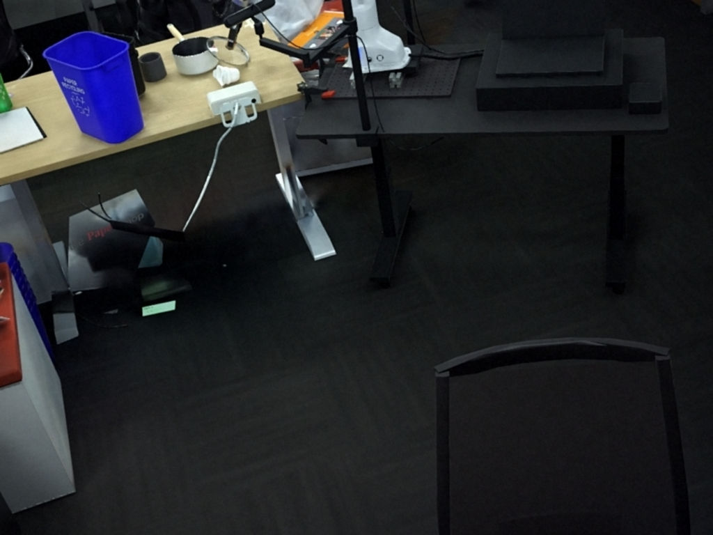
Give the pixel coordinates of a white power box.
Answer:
(230, 95)

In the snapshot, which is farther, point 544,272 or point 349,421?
point 544,272

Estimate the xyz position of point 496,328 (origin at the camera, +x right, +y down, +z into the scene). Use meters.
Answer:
(0.494, 0.215, 3.578)

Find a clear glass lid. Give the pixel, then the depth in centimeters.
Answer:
(228, 54), 375.8 centimeters

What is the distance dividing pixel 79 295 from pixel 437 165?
1.612 m

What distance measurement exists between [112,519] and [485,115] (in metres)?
1.746

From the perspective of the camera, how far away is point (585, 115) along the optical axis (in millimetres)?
3227

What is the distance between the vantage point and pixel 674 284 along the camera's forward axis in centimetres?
362.3

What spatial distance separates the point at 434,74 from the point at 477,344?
95.6 cm

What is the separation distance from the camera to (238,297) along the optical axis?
3.921 metres

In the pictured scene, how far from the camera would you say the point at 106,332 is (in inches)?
152.43

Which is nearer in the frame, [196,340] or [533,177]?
[196,340]

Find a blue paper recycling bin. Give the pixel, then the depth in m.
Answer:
[92,92], 3.325 m

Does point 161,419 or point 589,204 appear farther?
point 589,204

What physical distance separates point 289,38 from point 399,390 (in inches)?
65.35

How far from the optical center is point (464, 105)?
3.386 meters

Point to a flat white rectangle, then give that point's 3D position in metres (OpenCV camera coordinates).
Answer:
(20, 120), at (-1.221, -0.533, 3.691)

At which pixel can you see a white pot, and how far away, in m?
(200, 60), 3.759 m

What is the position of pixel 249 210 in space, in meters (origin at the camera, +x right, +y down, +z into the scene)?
(-0.461, -0.245, 4.376)

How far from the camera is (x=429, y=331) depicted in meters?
3.614

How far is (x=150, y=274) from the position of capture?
4.123m

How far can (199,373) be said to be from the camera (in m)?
3.617
